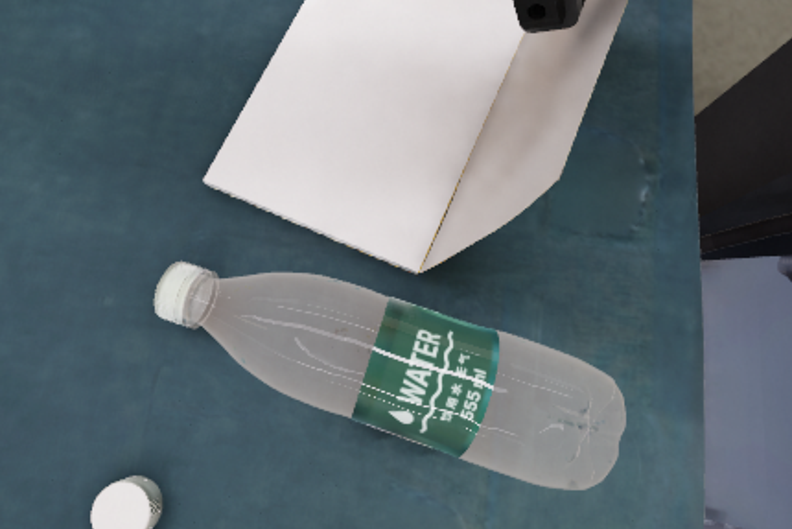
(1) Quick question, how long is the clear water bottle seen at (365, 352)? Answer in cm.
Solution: 21.0 centimetres
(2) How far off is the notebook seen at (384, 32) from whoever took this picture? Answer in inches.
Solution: 11.9 inches
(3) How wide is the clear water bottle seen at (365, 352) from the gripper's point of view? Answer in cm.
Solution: 6.1 centimetres
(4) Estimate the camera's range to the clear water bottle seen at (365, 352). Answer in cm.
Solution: 20.0 centimetres
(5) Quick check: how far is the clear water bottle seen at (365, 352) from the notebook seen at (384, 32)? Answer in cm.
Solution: 22.5 centimetres
